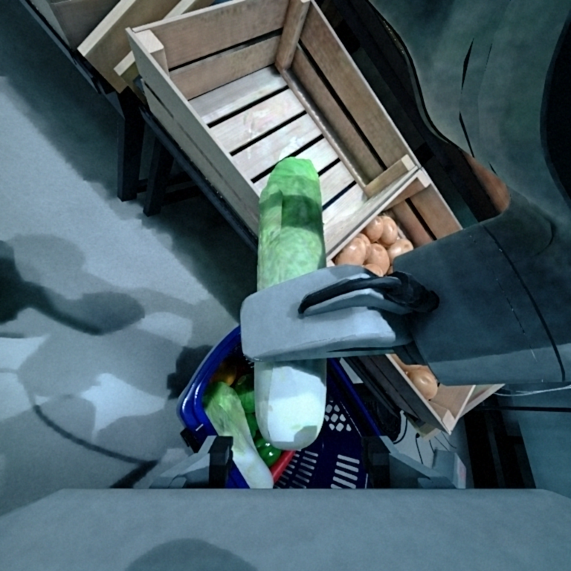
The blue basket located at column 353, row 401: how far in front of the fingers, along the direction the hand points, in metres? 0.384
distance gripper fingertips→the spot at pixel column 392, row 386, in metres? 0.433
Is the gripper currently to the right of the blue basket located at column 353, row 401, so that it must move left? Yes or no? No.
Is the spot at pixel column 263, row 213 inside 0.14 metres of the manipulator's finger tips? Yes or no? No.
So is the spot at pixel column 259, row 241 left of the fingers, or right of them? left
